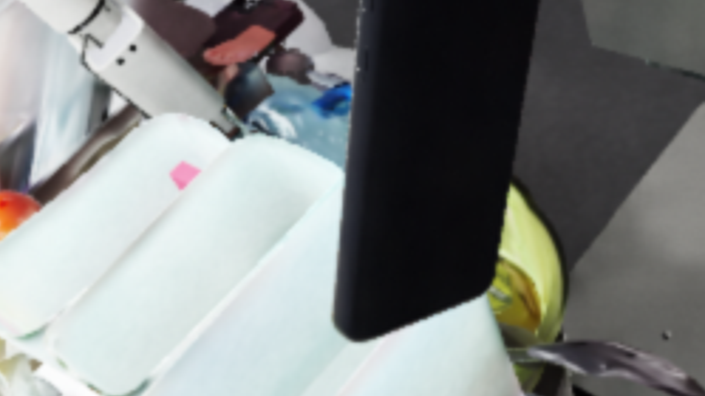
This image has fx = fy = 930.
[request] The translucent tub seen at (x=140, y=335) — depth (cm)? Round it. Digits only.
[reply] 49
[request] How much length does the translucent tub seen at (x=140, y=335) have (cm)? Round it. Digits only.
[reply] 16
